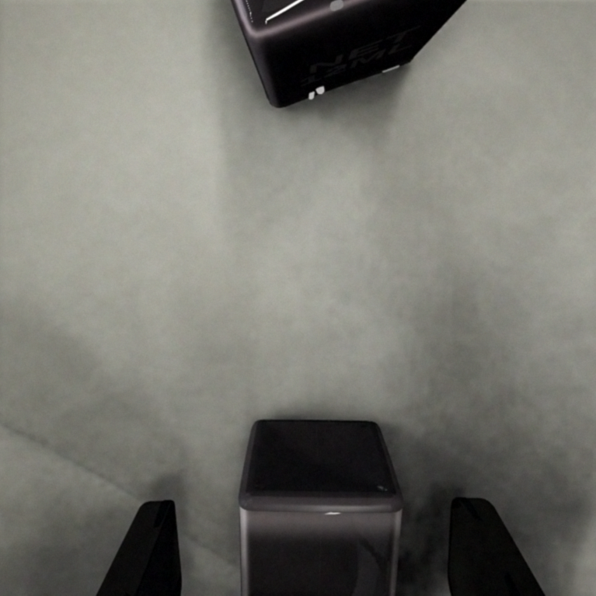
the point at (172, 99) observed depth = 0.087 m
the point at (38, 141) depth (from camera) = 0.087 m
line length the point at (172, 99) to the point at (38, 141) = 0.026 m
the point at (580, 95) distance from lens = 0.083 m
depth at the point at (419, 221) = 0.087 m
